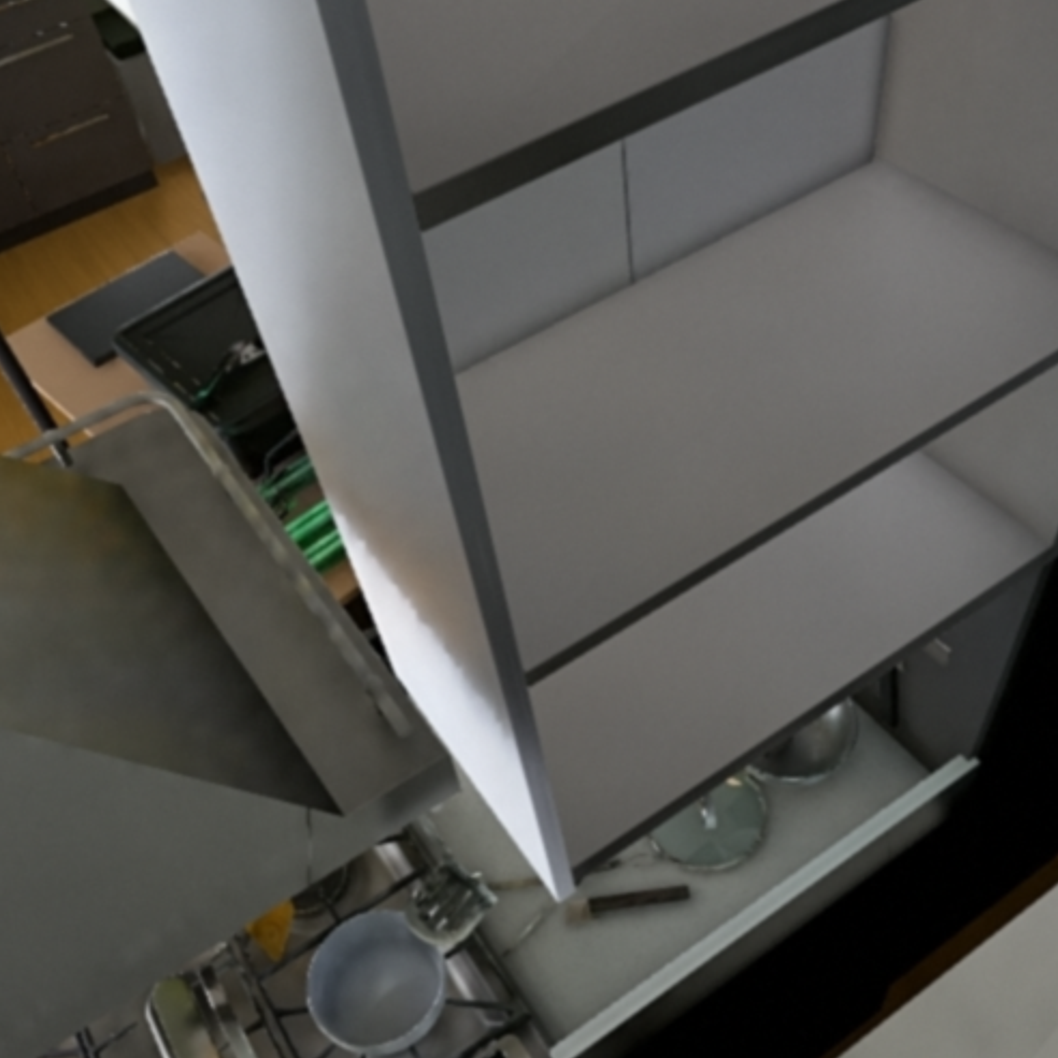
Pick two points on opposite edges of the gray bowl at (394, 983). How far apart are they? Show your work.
Actual size ≈ 18.1 cm
Opposite edges: (327, 938), (427, 1032)
Apparent size = √((427 - 327)² + (1032 - 938)²) = 137 px
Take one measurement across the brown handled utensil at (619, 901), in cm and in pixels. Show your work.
Actual size ≈ 17.0 cm
Opposite edges: (565, 914), (687, 887)
Apparent size = √((687 - 565)² + (914 - 887)²) = 125 px
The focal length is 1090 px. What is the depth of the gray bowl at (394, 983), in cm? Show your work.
Distance from the camera = focal length × actual size / apparent size = 1090 × 18.1 / 137 = 144.0 cm
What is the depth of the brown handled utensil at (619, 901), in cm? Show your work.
Distance from the camera = focal length × actual size / apparent size = 1090 × 17.0 / 125 = 148.2 cm
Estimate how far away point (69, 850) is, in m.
0.58
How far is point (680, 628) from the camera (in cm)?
109.3
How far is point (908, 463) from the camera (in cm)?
119.2
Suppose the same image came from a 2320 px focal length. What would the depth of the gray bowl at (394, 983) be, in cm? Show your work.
Distance from the camera = focal length × actual size / apparent size = 2320 × 18.1 / 137 = 306.5 cm
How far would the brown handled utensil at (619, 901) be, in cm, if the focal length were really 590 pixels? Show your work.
Distance from the camera = focal length × actual size / apparent size = 590 × 17.0 / 125 = 80.2 cm
